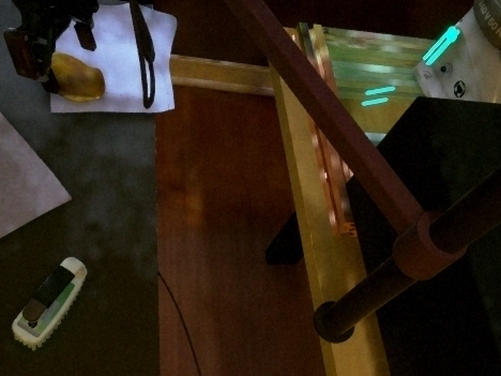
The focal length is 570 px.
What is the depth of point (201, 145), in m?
1.75
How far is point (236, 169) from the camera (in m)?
1.74
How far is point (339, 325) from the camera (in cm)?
65.7
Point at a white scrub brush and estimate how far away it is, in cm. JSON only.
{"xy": [62, 295], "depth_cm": 63.9}
